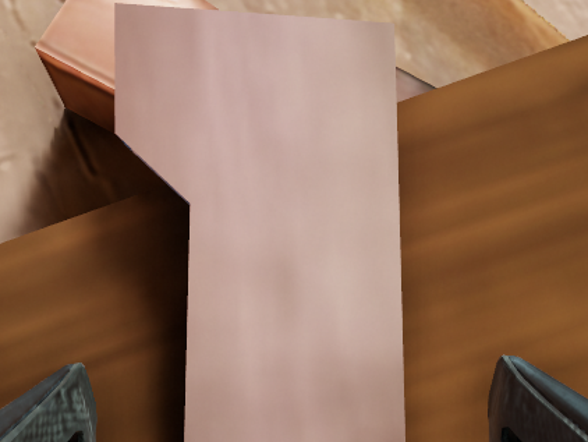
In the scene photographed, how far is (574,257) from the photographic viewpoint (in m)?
0.12

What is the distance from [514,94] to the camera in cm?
12.4

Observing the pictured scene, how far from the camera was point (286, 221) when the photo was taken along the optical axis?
4.19 inches

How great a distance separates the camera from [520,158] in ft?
0.40

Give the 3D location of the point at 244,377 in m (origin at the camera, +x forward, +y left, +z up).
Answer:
(0.101, 0.010, -0.031)

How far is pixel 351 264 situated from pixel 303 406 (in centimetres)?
3.0

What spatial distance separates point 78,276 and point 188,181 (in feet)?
0.11

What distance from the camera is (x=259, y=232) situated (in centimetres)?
10.6

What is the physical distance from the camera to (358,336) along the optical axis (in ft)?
0.34

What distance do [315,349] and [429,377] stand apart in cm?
2.8

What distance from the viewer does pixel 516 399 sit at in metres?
0.09

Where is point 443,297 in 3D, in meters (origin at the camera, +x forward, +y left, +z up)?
(0.116, -0.032, -0.017)

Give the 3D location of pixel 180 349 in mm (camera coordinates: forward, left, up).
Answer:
(111, 25, -28)

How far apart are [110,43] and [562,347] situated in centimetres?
14.9

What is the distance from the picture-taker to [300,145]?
0.357 ft

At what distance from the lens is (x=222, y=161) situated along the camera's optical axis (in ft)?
0.35
